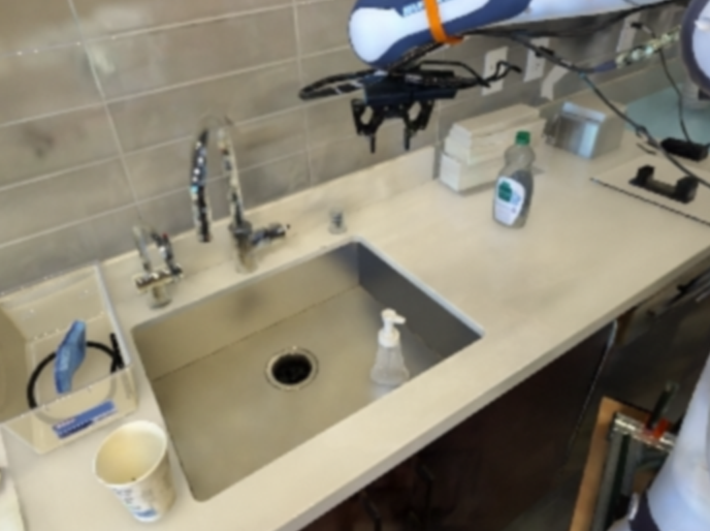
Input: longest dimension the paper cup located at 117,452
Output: 12.9 cm
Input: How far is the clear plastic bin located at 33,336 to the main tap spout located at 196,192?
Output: 49.4 cm
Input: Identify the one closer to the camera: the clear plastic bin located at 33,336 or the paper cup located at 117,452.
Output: the paper cup
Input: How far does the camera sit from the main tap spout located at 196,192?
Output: 73.8 cm
